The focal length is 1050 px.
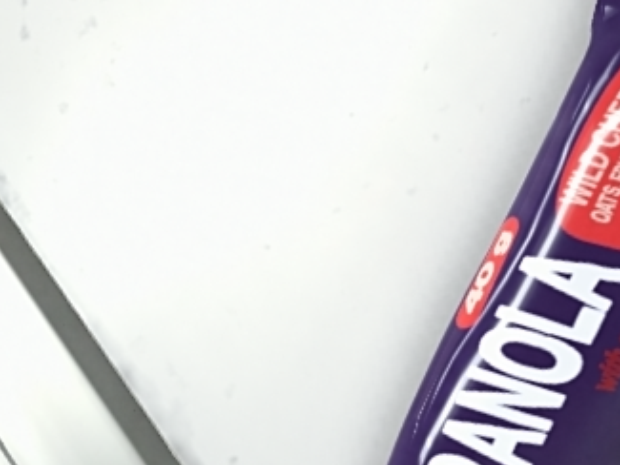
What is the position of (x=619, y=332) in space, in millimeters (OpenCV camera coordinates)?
(52, 17, 180)

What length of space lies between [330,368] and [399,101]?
2.19 inches

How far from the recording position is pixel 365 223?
215 mm

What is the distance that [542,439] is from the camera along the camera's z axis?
182 mm

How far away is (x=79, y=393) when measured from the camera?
22.6 centimetres

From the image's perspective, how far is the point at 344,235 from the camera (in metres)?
0.216

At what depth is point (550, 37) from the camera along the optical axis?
0.207m

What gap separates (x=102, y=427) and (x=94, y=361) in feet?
0.049

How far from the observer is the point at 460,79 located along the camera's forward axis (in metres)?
0.211

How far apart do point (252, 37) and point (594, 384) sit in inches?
3.99

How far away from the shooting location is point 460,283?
0.208m

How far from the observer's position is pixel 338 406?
0.699ft

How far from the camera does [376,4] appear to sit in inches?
8.58

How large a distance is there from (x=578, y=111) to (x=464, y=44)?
0.111 ft

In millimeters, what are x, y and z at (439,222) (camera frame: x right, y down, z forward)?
(26, -2, 210)

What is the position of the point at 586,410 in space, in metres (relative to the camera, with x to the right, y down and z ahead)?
(0.047, 0.031, 0.180)
